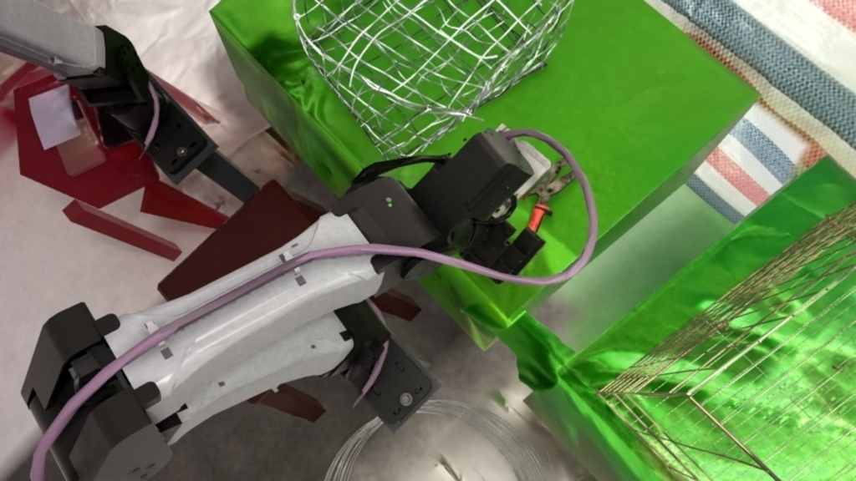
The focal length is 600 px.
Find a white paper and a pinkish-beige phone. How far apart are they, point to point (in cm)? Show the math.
White paper: at (57, 125), depth ≈ 104.4 cm
Pinkish-beige phone: at (83, 160), depth ≈ 102.3 cm
Difference in the image plane ≈ 8.6 cm
Depth difference = 104.4 − 102.3 = 2.1 cm
Total distance = √(difference in the image plane² + depth difference²) = √(8.6² + 2.1²) = 8.9 cm
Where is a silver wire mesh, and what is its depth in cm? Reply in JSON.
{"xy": [464, 113], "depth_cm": 60.7}
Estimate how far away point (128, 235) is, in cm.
118.4
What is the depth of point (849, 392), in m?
0.649
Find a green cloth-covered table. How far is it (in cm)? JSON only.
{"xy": [756, 239], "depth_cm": 70.4}
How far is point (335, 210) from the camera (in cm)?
44.6
